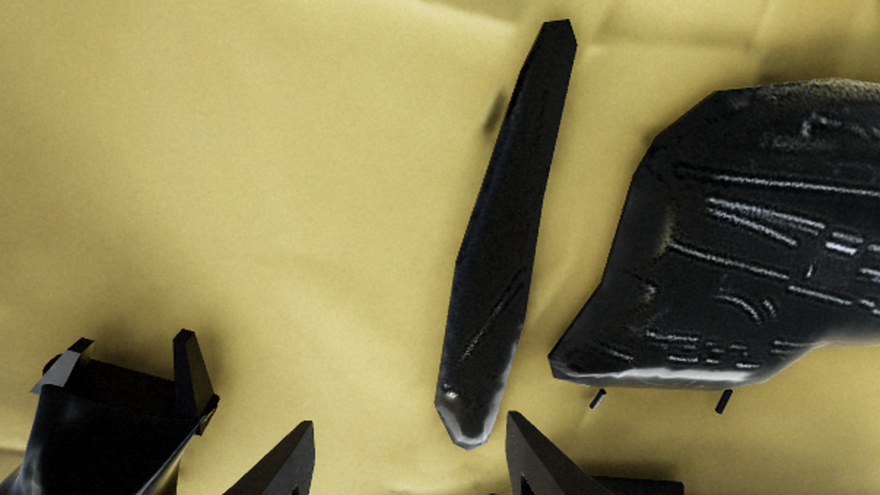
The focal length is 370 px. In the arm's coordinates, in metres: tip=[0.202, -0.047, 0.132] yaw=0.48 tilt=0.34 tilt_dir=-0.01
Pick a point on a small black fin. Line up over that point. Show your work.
Small black fin: pixel (489, 286)
Spot straight below the gripper: (377, 330)
Offset right in the image ≈ 0.039 m
Offset up in the image ≈ 0.023 m
Image right, in the arm's axes = (cos(yaw), sin(yaw)) = (cos(0.48), sin(0.48)) = (0.887, 0.462)
Image up, in the arm's axes = (-sin(yaw), cos(yaw)) = (-0.462, 0.887)
Move = offset right · image right + offset up · image up = 0.039 · (0.887, 0.462) + 0.023 · (-0.462, 0.887) = (0.024, 0.038) m
Target = tip + move = (0.202, -0.047) + (0.024, 0.038) = (0.226, -0.009) m
Distance to move = √(0.024² + 0.038²) = 0.045 m
Lined up before moving (within 0.02 m)? 0.045 ≥ 0.02, so no
